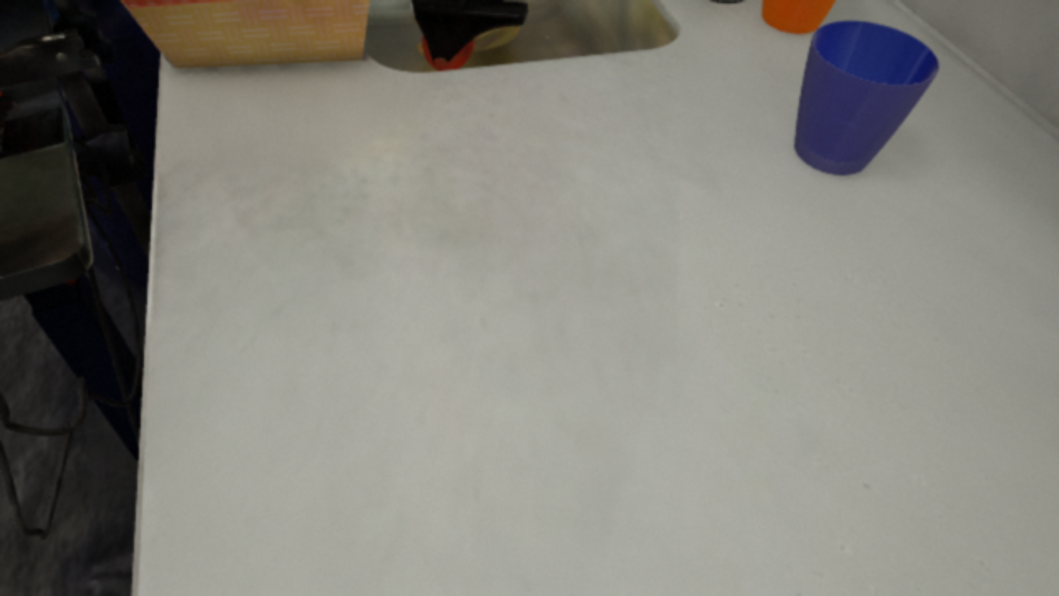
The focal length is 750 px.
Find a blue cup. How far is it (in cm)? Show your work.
Pixel: (844, 93)
Edges: (844, 175), (882, 24)
Apparent size = √((882 - 844)² + (175 - 24)²) = 156 px
Real size ≈ 9.9 cm
Distance = focal length × real size / apparent size = 750 × 9.9 / 156 = 47.6 cm
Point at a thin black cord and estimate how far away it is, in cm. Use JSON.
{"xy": [10, 487], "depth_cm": 49.5}
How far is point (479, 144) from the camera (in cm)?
51.2
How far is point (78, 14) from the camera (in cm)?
74.9
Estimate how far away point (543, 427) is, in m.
0.365
